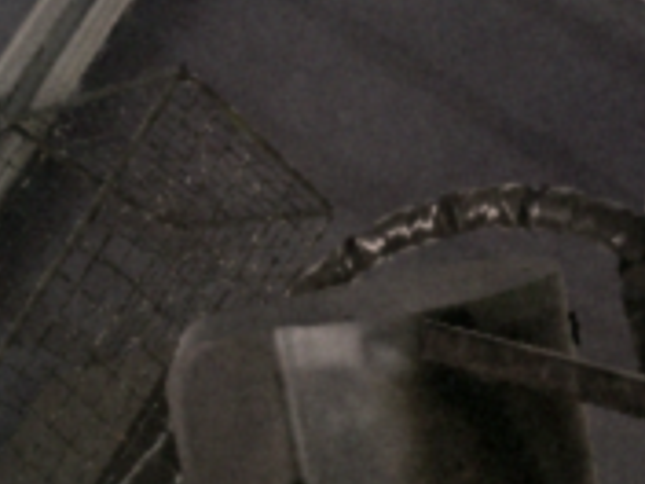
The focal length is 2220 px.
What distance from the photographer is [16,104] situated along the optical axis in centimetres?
86.1

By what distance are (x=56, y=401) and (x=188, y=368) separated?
45.0 cm

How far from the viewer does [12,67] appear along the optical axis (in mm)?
855

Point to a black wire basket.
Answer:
[56, 265]

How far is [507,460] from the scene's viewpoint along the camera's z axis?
0.370 metres

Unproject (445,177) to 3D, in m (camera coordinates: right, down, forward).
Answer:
(0.051, -0.026, 0.916)

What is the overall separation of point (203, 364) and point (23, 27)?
1.651 feet

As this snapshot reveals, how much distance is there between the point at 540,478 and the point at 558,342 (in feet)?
0.078

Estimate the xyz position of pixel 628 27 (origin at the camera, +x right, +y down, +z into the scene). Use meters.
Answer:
(0.132, -0.092, 0.954)

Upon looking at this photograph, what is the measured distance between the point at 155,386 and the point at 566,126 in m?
0.265

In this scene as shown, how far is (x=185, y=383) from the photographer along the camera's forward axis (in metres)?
0.377

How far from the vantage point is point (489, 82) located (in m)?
0.932

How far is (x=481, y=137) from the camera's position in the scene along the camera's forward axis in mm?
925

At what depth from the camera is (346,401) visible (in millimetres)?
370

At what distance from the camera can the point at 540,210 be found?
0.466 m
